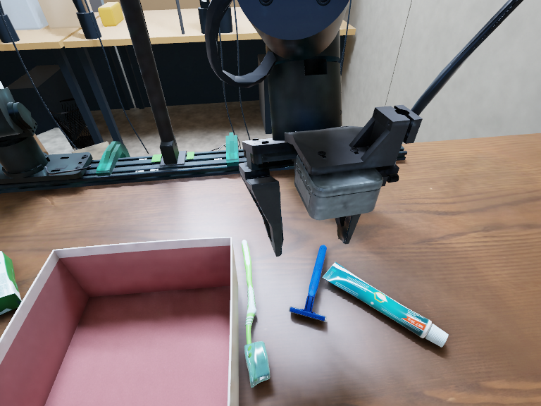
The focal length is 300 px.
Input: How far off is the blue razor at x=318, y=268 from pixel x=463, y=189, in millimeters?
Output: 331
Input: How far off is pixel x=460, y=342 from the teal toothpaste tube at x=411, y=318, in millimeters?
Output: 59
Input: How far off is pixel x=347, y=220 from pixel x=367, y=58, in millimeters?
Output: 1573
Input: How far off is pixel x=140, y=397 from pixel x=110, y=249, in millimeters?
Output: 151
